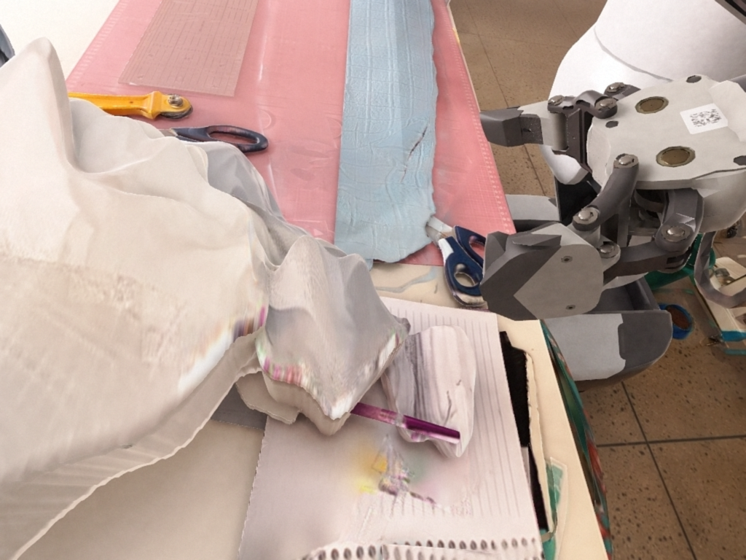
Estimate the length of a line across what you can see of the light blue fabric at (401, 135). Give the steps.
Real size ≈ 14.1 cm
Endpoints: (341, 131), (435, 138)
Size in pixels = √((435 - 341)² + (138 - 131)²) = 94 px
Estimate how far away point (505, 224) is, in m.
0.48
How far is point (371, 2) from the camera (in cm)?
72.1
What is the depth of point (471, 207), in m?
0.48
